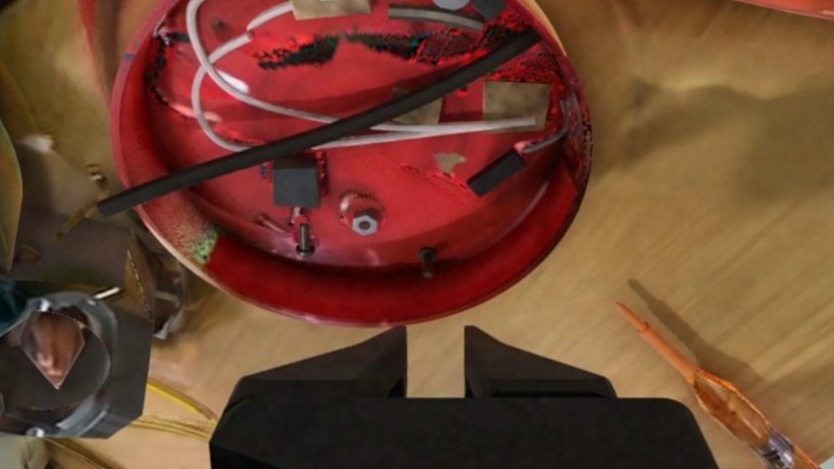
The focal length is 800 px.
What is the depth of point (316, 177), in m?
0.21
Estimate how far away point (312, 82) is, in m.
0.19
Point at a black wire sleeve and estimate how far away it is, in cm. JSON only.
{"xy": [244, 157], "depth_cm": 19.1}
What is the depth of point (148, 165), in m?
0.20
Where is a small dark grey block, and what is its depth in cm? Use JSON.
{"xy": [489, 177], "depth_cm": 21.2}
